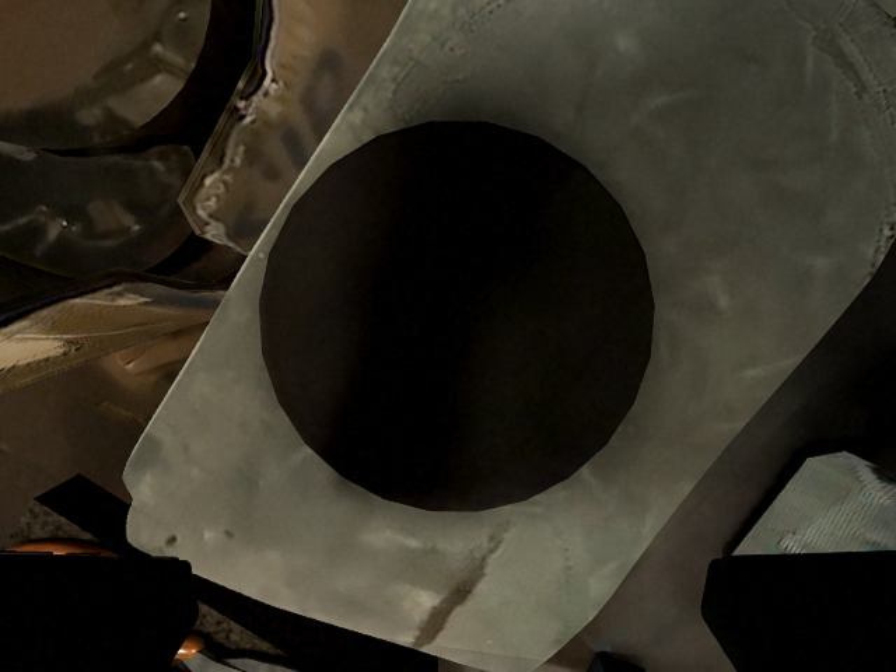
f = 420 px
(1) How wide is the black disc at (384, 280), for grasping purposes?
Solution: 3.5 in, roughly.
